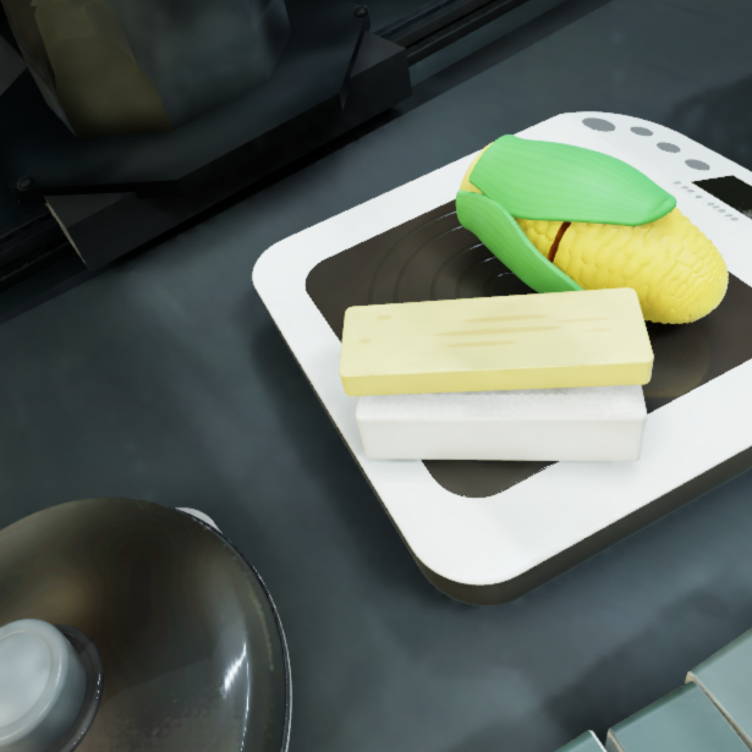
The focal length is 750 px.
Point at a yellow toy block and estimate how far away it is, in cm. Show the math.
Location: (499, 342)
Edges: (341, 348), (647, 335)
Span in pixels = sqrt((647 - 341)**2 + (348 - 335)**2) = 306 px
Actual span ~ 7.5 cm
Depth = focal length * actual span / span in pixels = 750 * 7.5 / 306 = 18.4 cm
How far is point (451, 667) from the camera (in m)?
0.199
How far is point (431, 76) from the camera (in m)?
0.418
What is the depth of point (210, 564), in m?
0.192
